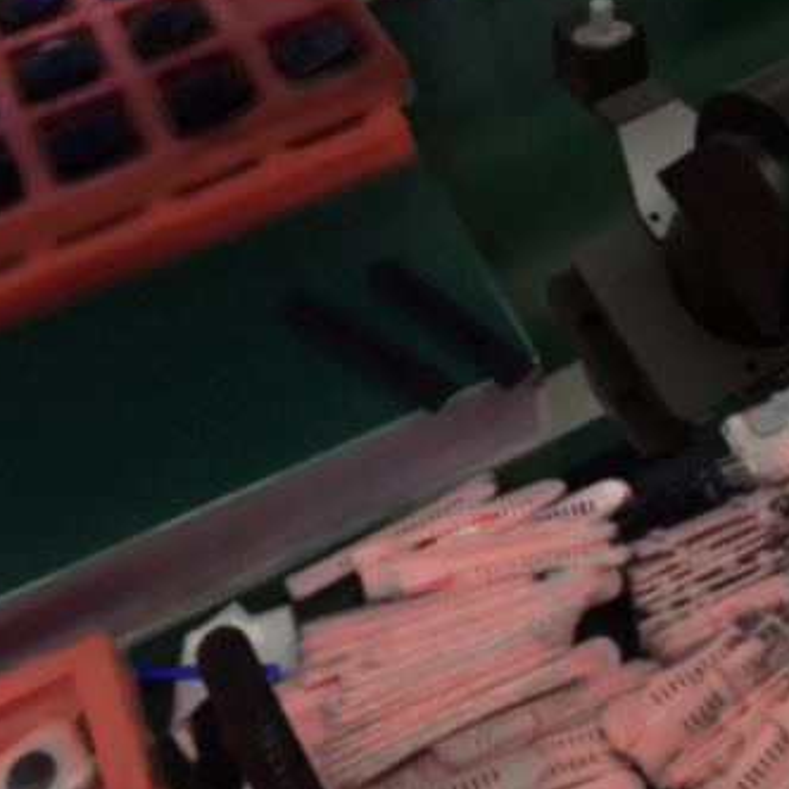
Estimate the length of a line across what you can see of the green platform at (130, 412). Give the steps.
Physical size ≈ 18.8 cm
Edges: (79, 299), (216, 600)
Size in pixels = √((216 − 79)² + (600 − 299)²) = 331 px
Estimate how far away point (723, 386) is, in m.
0.361
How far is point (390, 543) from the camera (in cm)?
62.1
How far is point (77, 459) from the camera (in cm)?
58.9
